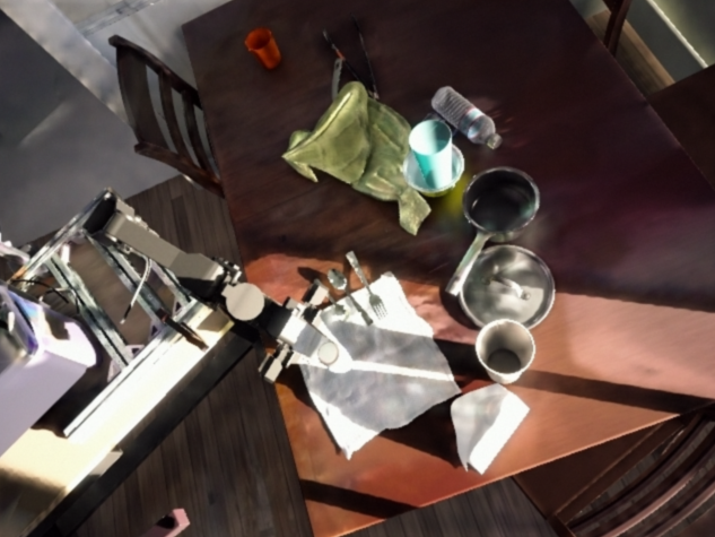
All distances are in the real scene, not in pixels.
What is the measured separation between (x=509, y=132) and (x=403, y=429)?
0.707 metres

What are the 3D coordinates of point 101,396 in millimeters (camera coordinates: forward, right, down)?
(1155, -579, 288)

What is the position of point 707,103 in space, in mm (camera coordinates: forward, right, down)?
(1403, 960, -452)

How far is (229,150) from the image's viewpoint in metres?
1.383

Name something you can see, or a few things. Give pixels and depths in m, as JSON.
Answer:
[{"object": "white cloth", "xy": [415, 375], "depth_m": 1.051}, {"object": "light green cloth", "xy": [365, 126], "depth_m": 1.222}, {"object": "steel saucepan", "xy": [506, 195], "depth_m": 1.134}, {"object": "clear plastic bottle", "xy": [471, 128], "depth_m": 1.155}, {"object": "chair", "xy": [203, 175], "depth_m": 1.348}]

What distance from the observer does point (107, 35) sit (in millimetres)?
1574

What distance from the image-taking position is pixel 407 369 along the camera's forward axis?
105.9cm

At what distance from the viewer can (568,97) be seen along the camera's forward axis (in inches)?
46.51

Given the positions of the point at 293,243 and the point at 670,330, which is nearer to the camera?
the point at 670,330

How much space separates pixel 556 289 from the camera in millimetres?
1041

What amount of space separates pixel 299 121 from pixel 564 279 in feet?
2.538

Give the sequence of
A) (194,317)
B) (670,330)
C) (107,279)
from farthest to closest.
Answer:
1. (107,279)
2. (194,317)
3. (670,330)

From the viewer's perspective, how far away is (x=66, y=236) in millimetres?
1362

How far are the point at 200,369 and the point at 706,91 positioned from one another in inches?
75.43

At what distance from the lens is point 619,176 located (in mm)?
1087

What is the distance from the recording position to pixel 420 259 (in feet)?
3.731

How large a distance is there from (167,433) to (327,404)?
1.035 meters

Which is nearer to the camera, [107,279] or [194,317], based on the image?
[194,317]
